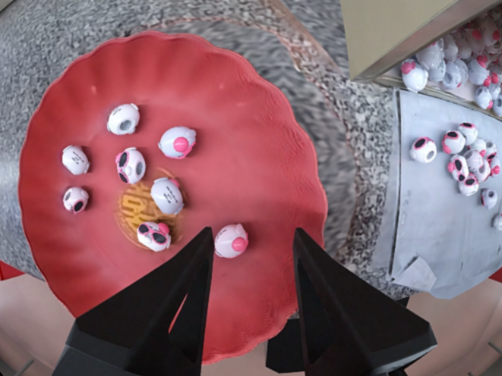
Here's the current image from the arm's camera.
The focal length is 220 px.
From the tips of the fingers, how far forward along the approach axis is the surface at (272, 110)? Roughly is fine. -> 6 centimeters.
How far laterally do the gripper fingers have to travel to be aligned with the surface at (184, 198)? Roughly is fine. -> Left 5 centimeters.
Estimate depth: the surface at (184, 198). Roughly is fine. -> 17 centimeters.
Give me the fingertip distance to the surface at (39, 192). Roughly is fine. -> 20 centimeters.
Lateral shift needed to align the end effector with the surface at (272, 110)? Roughly is fine. -> Right 1 centimeter.
Which direction along the image's vertical axis must the gripper shift to point at the surface at (272, 110)? -> Up.
